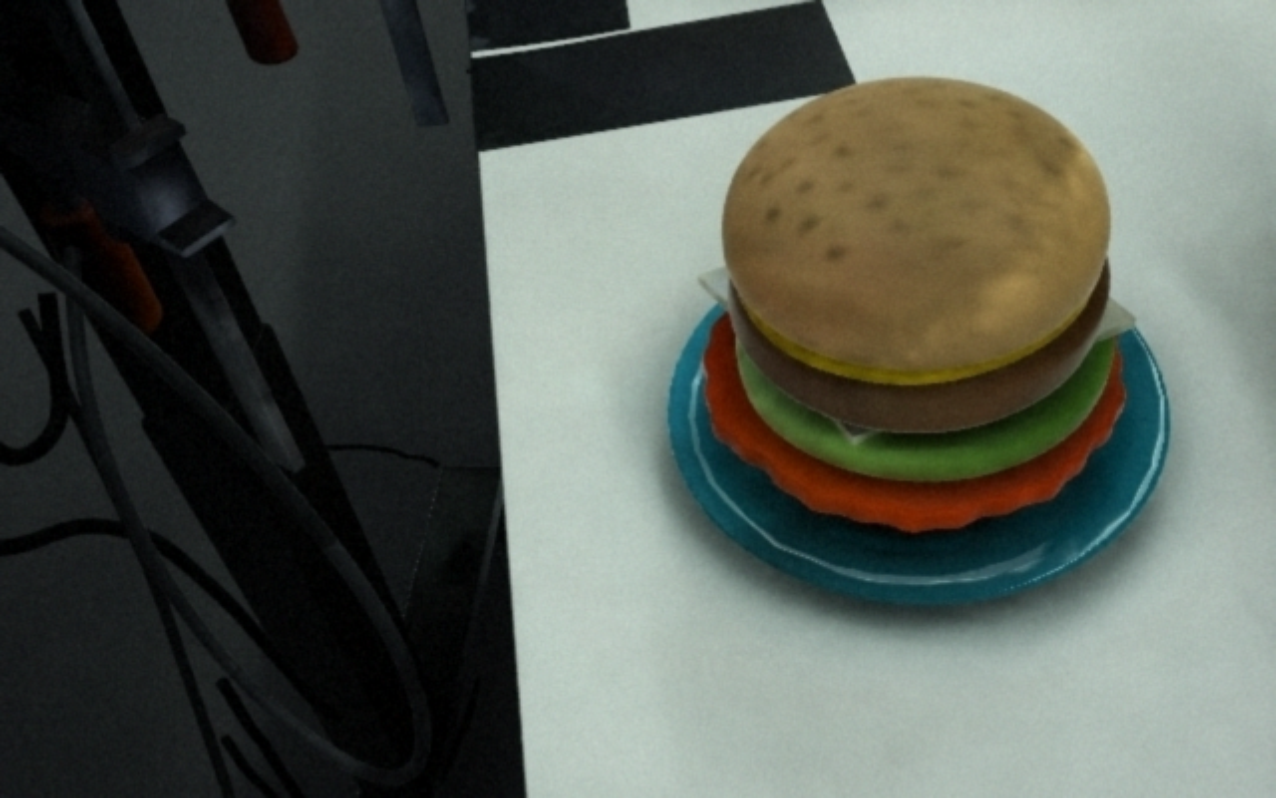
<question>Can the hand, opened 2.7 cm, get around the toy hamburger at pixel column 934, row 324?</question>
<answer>Nope.</answer>
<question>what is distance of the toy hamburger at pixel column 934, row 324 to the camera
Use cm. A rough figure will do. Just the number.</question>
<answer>19</answer>
